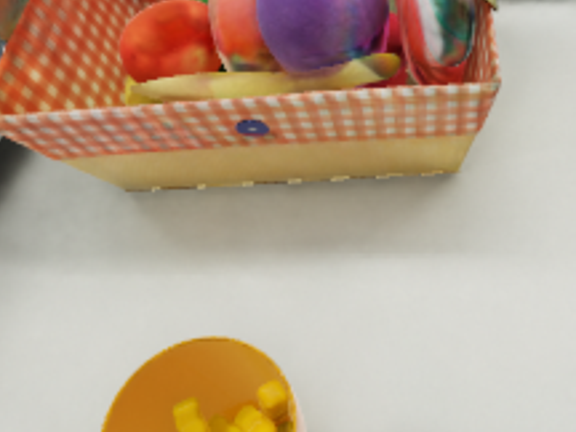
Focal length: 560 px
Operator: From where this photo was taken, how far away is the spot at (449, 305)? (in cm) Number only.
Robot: 30.2
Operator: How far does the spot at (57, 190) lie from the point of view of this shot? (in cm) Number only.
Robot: 41.6
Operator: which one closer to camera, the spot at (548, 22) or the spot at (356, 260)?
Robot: spot at (356, 260)
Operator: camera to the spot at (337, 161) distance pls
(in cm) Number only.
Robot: 33.5
